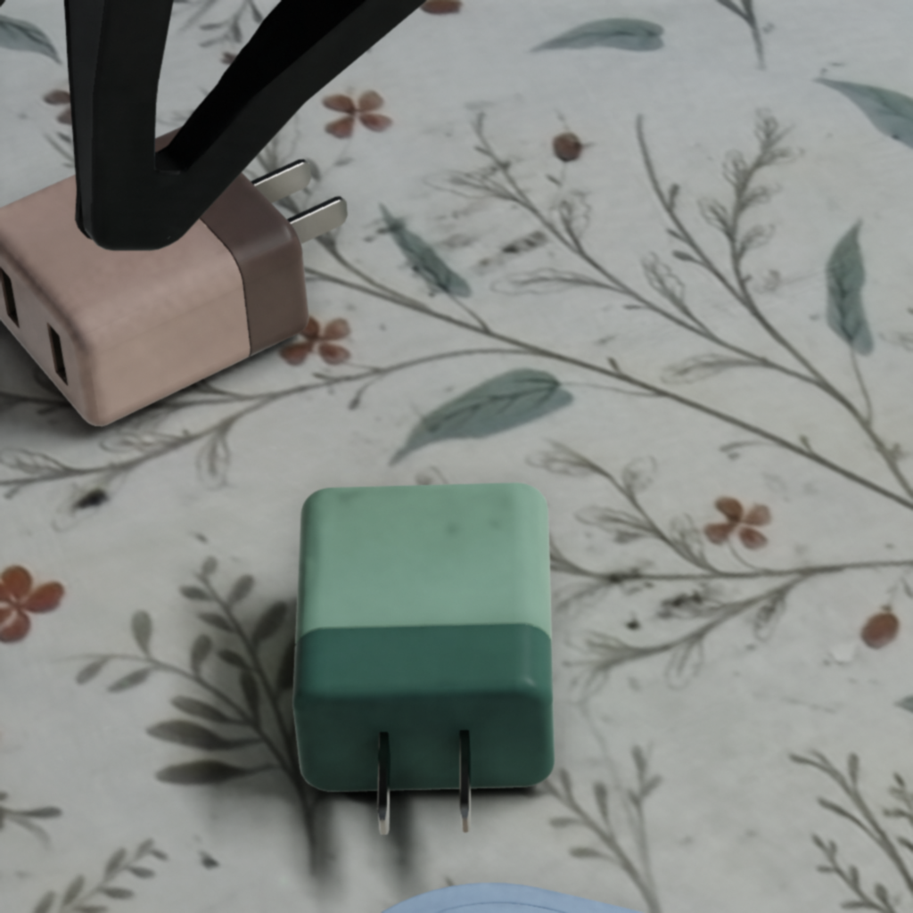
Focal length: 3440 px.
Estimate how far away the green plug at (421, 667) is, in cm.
56.6
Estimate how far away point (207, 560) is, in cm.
58.9
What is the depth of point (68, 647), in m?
0.577
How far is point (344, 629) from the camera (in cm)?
54.1
